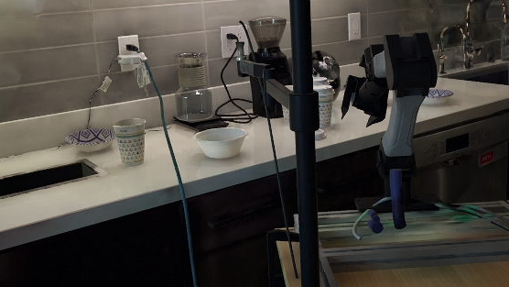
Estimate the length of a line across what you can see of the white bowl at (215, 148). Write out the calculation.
Real span ≈ 11.9 cm
Opposite edges: (199, 145), (243, 140)
Span in the image = √((243 - 199)² + (145 - 140)²) = 44 px
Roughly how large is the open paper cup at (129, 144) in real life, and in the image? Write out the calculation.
Real span ≈ 13.4 cm
Opposite edges: (129, 119), (129, 166)
Span in the image = 166 - 119 = 47 px
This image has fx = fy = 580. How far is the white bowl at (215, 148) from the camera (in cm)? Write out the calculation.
Depth = focal length × real span / span in the image = 580 × 11.9 / 44 = 156.9 cm
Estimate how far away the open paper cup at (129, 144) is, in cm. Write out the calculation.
Depth = focal length × real span / span in the image = 580 × 13.4 / 47 = 165.4 cm
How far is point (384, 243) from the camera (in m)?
1.30
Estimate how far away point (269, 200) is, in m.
1.55
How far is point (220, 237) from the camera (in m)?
1.48
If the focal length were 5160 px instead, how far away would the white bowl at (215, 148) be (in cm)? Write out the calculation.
Depth = focal length × real span / span in the image = 5160 × 11.9 / 44 = 1395.5 cm
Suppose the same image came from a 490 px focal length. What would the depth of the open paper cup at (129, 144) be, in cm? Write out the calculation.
Depth = focal length × real span / span in the image = 490 × 13.4 / 47 = 139.7 cm
